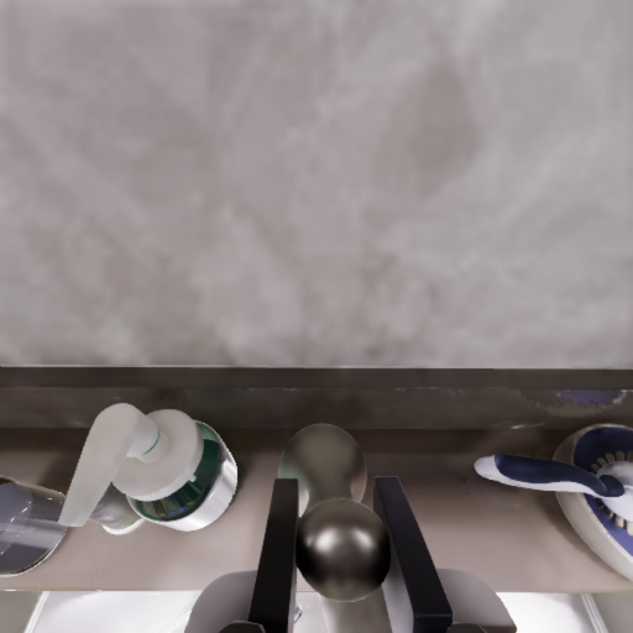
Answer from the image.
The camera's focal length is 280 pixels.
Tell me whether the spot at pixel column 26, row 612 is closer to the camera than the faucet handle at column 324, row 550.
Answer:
No
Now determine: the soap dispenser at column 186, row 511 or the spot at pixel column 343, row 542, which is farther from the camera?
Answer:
The soap dispenser at column 186, row 511
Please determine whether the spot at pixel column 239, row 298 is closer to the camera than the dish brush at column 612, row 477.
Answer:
Yes
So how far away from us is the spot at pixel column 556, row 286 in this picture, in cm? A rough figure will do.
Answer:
18 cm
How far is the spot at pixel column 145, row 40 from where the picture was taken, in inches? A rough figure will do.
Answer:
4 in
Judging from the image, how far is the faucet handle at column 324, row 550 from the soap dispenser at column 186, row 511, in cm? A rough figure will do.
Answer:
20 cm
